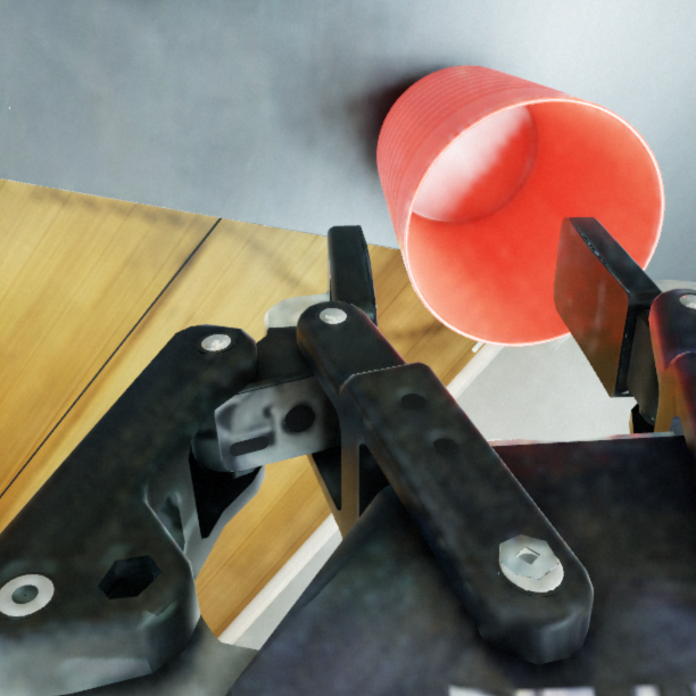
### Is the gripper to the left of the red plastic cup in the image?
Yes.

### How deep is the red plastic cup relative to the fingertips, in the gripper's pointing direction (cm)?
11.8

